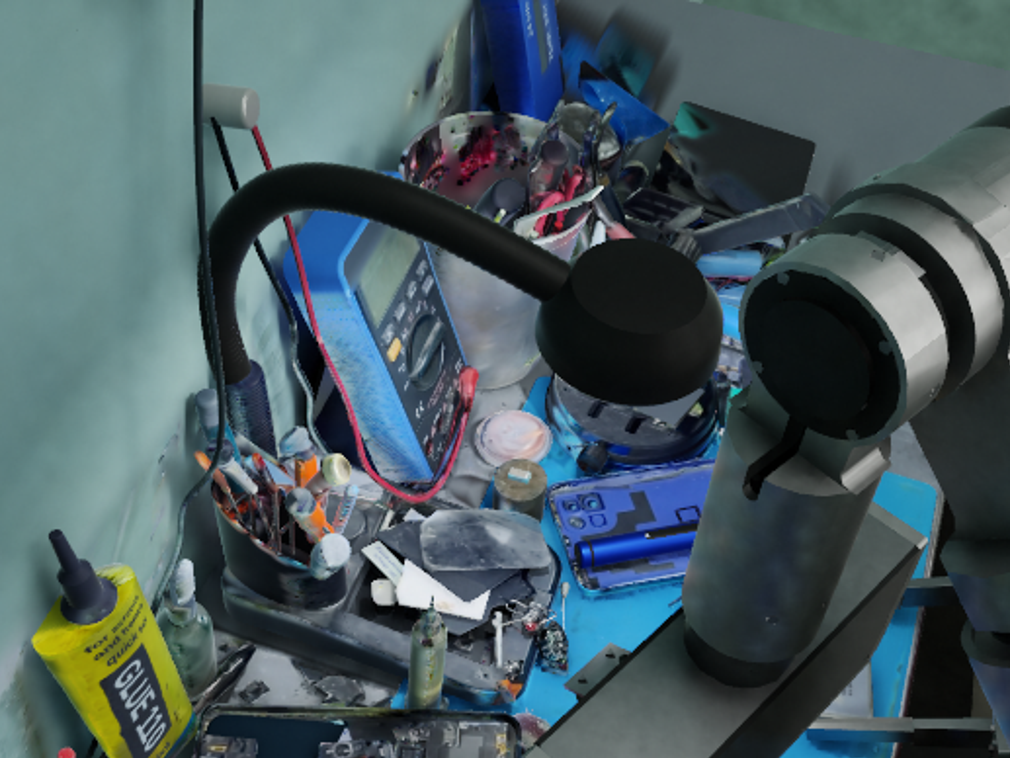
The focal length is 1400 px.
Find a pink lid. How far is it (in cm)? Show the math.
Position in the image: (508, 428)
Opposite edges: (474, 441), (550, 433)
Apparent span = √((550 − 474)² + (441 − 433)²) = 76 px
Actual span ≈ 4.7 cm
Depth = focal length × actual span ÷ apparent span = 1400 × 4.7 ÷ 76 = 86.6 cm
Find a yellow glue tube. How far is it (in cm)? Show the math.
Position in the image: (104, 684)
Opposite edges: (76, 709), (167, 648)
Apparent span = √((167 − 76)² + (709 − 648)²) = 110 px
Actual span ≈ 5.2 cm
Depth = focal length × actual span ÷ apparent span = 1400 × 5.2 ÷ 110 = 66.2 cm
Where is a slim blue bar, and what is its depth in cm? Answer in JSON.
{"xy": [676, 536], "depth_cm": 81.6}
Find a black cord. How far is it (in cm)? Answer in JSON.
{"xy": [196, 88], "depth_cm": 52.7}
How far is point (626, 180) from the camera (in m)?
1.017
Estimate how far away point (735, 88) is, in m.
1.130
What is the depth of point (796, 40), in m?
1.178
